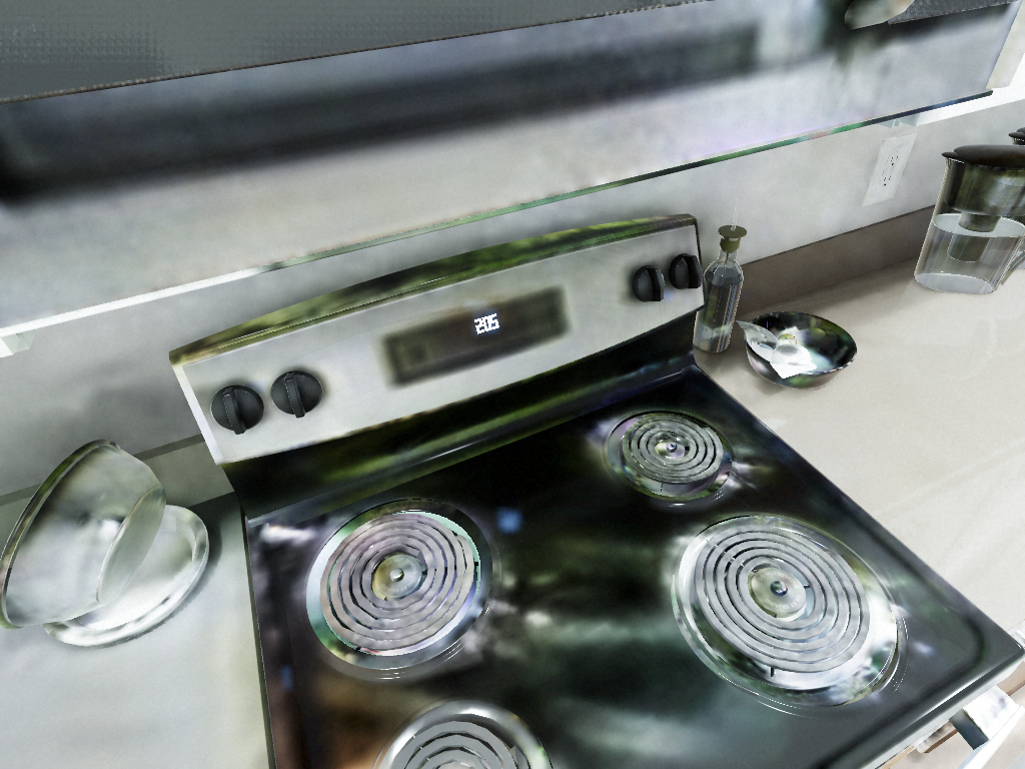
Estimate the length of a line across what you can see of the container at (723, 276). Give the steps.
True size ≈ 25.8 cm
Edges: (708, 352), (737, 206)
Size in the image = sqrt((737 - 708)^2 + (352 - 206)^2) = 149 px
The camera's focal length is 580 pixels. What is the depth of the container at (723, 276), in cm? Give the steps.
Distance from the camera = focal length * true size / size in the image = 580 * 25.8 / 149 = 100.4 cm
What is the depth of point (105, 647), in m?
0.69
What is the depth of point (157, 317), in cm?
69.0
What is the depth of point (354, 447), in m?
0.83
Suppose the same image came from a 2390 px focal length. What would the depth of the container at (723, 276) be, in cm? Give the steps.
Distance from the camera = focal length * true size / size in the image = 2390 * 25.8 / 149 = 413.8 cm
